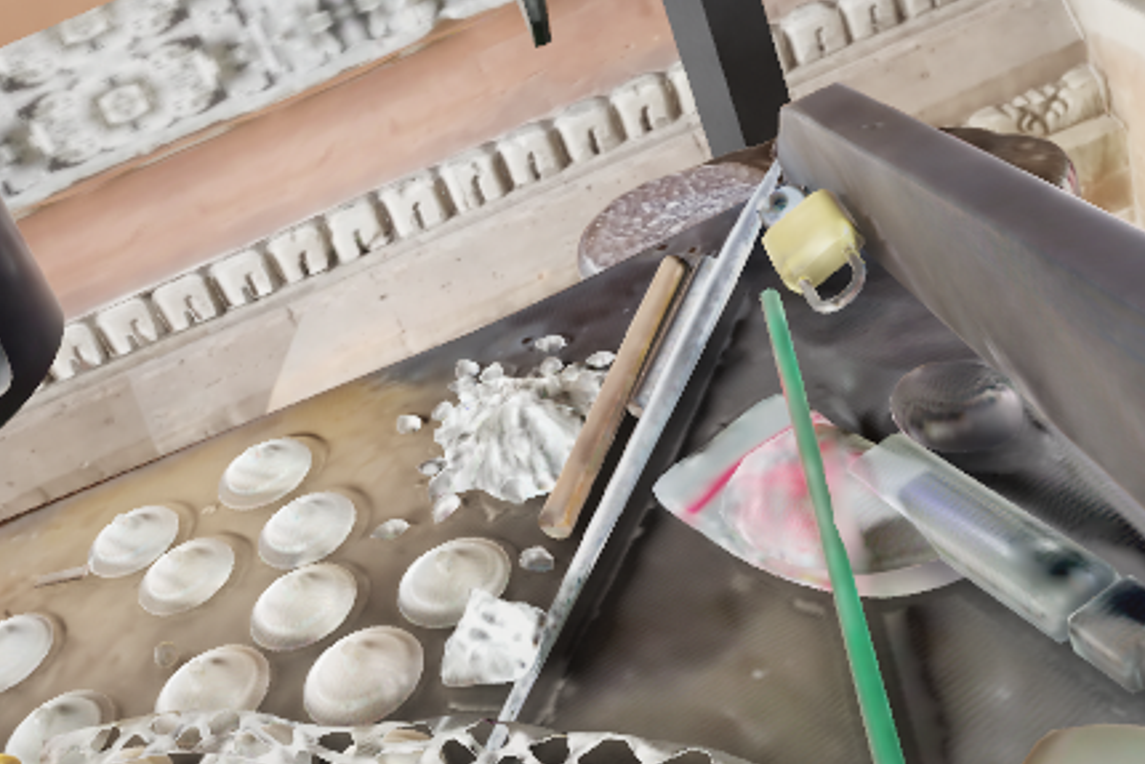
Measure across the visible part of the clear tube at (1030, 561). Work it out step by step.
Actual size ≈ 1.7 cm
Endpoints: (1004, 601), (1051, 530)
Apparent size = √((1051 - 1004)² + (601 - 530)²) = 85 px
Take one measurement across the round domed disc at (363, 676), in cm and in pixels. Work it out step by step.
Actual size ≈ 2.9 cm
Endpoints: (303, 707), (420, 649)
Apparent size = √((420 - 303)² + (707 - 649)²) = 131 px
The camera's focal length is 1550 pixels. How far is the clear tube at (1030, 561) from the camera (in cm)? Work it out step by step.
Distance from the camera = focal length × actual size / apparent size = 1550 × 1.7 / 85 = 31.0 cm
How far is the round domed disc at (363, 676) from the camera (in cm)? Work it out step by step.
Distance from the camera = focal length × actual size / apparent size = 1550 × 2.9 / 131 = 34.3 cm
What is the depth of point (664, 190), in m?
0.810
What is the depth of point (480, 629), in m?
0.344
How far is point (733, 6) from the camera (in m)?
0.937
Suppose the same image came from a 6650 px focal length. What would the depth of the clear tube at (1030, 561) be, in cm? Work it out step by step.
Distance from the camera = focal length × actual size / apparent size = 6650 × 1.7 / 85 = 133.0 cm
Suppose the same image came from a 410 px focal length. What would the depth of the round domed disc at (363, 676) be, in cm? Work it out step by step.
Distance from the camera = focal length × actual size / apparent size = 410 × 2.9 / 131 = 9.1 cm
